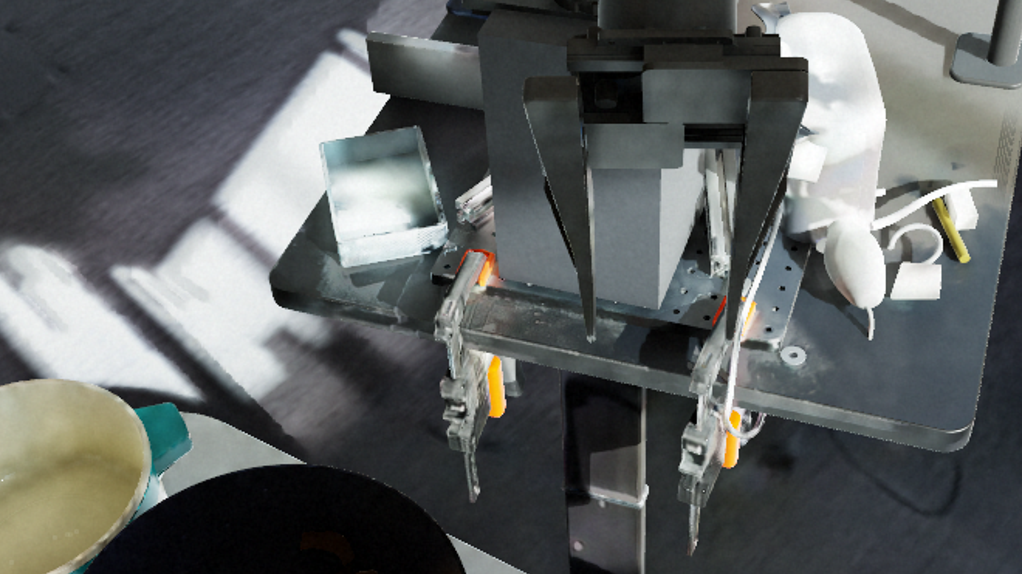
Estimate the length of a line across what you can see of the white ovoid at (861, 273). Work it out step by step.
Real span ~ 4.4 cm
Edges: (837, 288), (884, 260)
Apparent span = sqrt((884 - 837)**2 + (288 - 260)**2) = 55 px
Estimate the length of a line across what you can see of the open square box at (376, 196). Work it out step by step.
Real span ~ 9.8 cm
Edges: (329, 205), (436, 186)
Apparent span = sqrt((436 - 329)**2 + (205 - 186)**2) = 109 px
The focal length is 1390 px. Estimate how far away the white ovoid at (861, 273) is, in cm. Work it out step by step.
Distance from the camera = focal length * real span / apparent span = 1390 * 4.4 / 55 = 111.2 cm
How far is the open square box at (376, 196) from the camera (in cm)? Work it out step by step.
Distance from the camera = focal length * real span / apparent span = 1390 * 9.8 / 109 = 125.0 cm
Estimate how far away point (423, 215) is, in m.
1.275
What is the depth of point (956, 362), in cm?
109.7
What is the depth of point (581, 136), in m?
0.539
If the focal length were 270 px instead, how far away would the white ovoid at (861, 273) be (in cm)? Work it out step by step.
Distance from the camera = focal length * real span / apparent span = 270 * 4.4 / 55 = 21.6 cm
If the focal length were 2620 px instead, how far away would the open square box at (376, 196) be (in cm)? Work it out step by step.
Distance from the camera = focal length * real span / apparent span = 2620 * 9.8 / 109 = 235.6 cm
